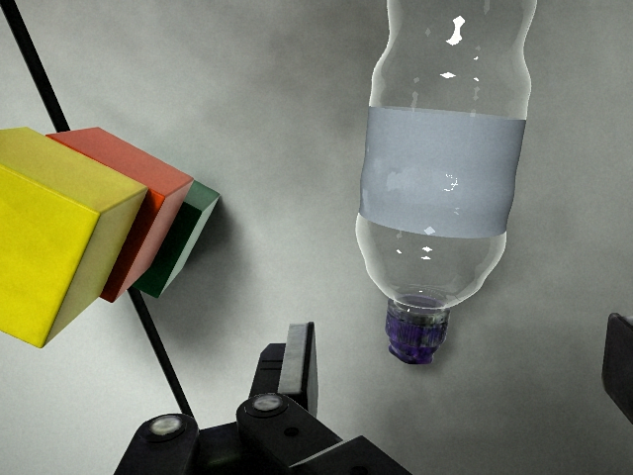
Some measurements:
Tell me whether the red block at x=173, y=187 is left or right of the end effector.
Confirmed: left.
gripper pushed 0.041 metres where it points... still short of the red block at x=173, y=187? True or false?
true
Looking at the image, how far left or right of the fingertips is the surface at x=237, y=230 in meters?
0.090 metres left, roughly.
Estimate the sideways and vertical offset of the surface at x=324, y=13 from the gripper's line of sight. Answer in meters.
0.041 metres left and 0.100 metres up to line up with the surface at x=324, y=13.
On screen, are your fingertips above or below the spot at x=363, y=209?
The fingertips appear below the spot at x=363, y=209 in the picture.
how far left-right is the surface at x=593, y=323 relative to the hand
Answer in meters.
That's 0.116 metres right.
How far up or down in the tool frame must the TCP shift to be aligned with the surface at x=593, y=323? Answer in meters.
The up/down offset of the surface at x=593, y=323 from the tool axis, in the end effector's frame, is 0.069 metres down.
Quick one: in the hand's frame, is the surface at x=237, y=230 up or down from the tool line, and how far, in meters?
The gripper's vertical error to the surface at x=237, y=230, expressed in its own frame, is 0.014 metres down.
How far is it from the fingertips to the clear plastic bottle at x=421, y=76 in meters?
About 0.119 metres.
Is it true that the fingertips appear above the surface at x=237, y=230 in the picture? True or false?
False.
